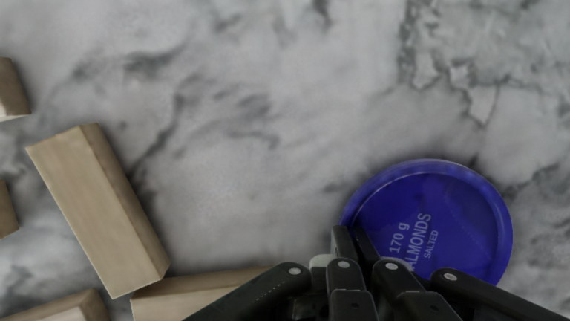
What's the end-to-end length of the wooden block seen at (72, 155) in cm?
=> 7.5
